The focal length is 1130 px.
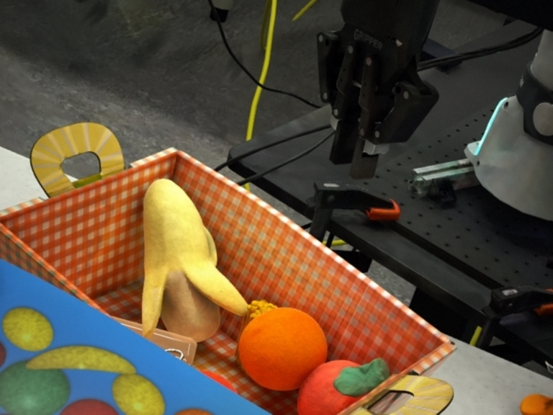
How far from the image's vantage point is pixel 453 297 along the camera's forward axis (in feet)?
3.93

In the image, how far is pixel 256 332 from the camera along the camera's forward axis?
2.484ft

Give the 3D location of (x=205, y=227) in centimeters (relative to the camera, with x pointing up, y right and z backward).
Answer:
(-1.5, -5.3, -84.7)

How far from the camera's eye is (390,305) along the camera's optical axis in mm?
762

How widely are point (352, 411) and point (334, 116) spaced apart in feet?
1.07

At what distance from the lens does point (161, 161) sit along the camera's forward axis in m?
0.84

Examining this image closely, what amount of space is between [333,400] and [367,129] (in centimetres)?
24.7

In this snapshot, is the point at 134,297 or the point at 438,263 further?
the point at 438,263

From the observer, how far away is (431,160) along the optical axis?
1.41 meters

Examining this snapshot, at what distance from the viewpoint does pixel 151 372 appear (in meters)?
0.53

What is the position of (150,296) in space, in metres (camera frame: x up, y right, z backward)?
(-0.061, -0.087, -0.781)

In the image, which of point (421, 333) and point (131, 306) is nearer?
point (421, 333)

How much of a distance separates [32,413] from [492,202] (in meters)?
0.95

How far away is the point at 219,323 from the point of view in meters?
0.85

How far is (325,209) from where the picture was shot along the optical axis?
1.25 meters

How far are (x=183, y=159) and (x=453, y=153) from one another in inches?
25.82

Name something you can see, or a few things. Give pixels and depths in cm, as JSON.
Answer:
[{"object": "yellow banana", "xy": [185, 282], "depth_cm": 78.6}, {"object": "orange toy", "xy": [274, 354], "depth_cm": 74.6}]

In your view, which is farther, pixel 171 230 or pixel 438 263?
pixel 438 263
